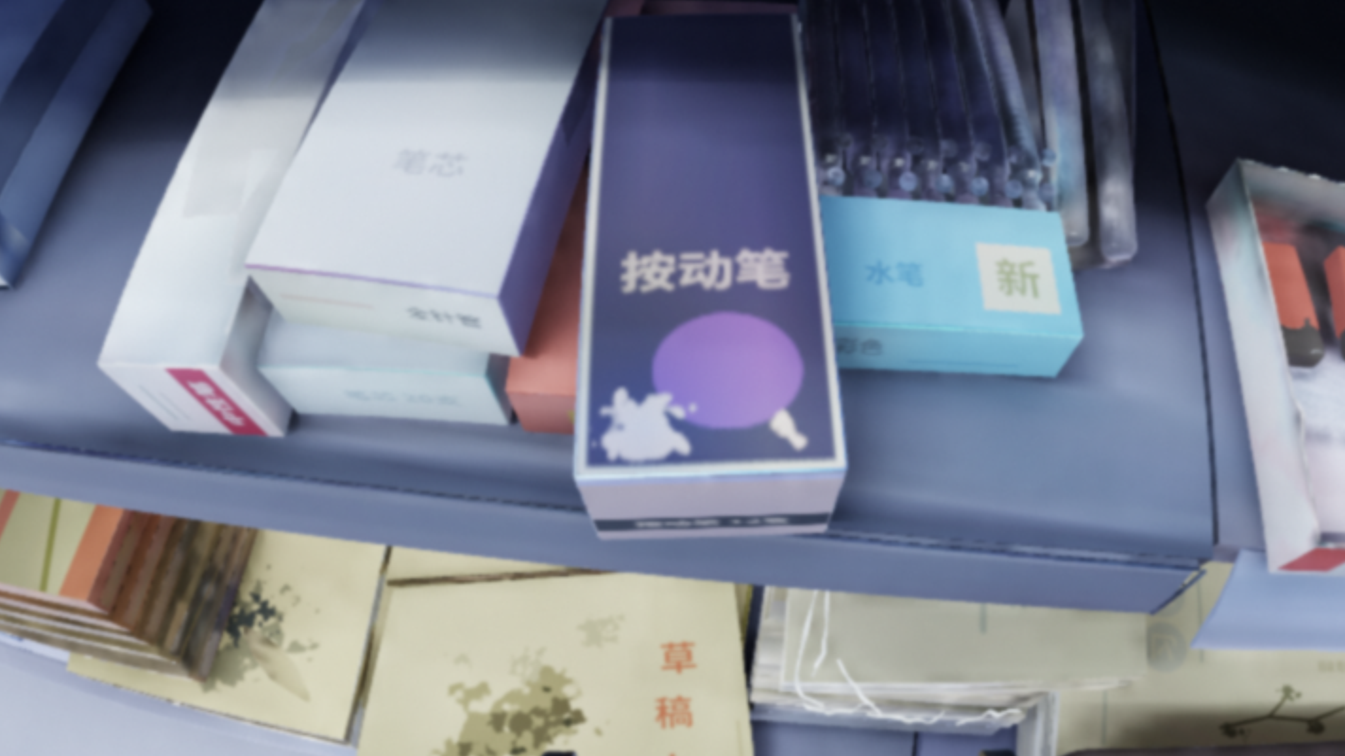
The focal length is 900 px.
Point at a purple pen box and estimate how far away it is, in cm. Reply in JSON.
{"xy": [730, 360], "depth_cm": 17.8}
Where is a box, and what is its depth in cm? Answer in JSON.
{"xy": [452, 208], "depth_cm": 19.7}
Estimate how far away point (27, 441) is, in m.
0.234
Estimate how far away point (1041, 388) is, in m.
0.252
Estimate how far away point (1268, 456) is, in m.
0.236
